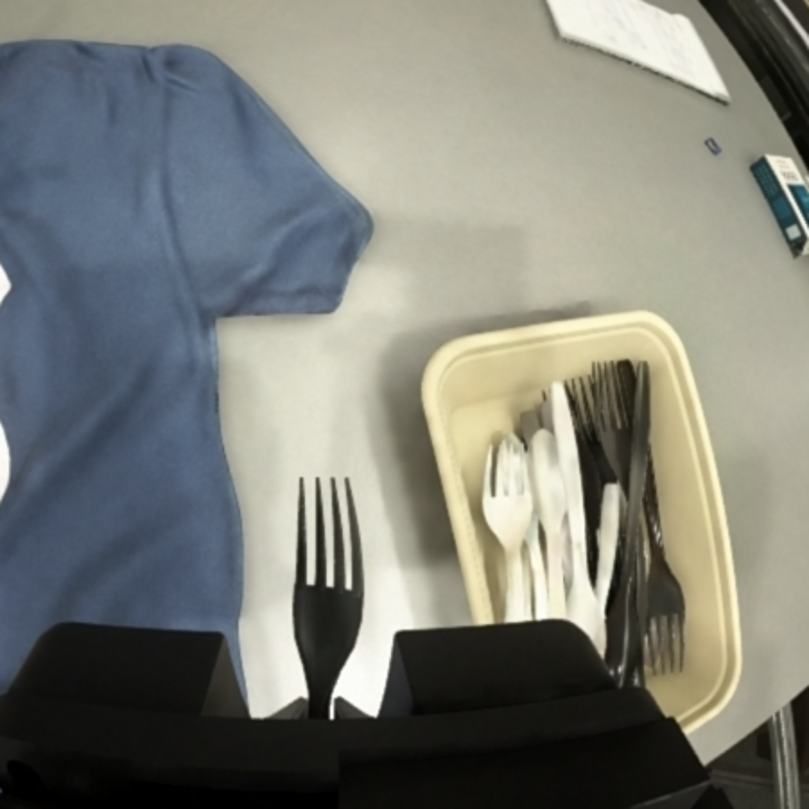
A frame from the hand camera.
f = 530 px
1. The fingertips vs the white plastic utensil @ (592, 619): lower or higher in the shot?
The fingertips are lower in the shot.
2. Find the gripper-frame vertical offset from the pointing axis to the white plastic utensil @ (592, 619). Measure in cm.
Shift 3.5 centimetres down.
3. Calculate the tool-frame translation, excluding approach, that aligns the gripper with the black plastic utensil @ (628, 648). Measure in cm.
Move the gripper 15.4 centimetres to the right and 5.1 centimetres down.
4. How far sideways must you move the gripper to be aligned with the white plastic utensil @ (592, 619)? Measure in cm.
Around 13.1 centimetres to the right.
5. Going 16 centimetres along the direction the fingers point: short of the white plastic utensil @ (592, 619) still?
no
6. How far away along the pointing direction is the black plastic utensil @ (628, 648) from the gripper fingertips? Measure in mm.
Something like 60 millimetres.
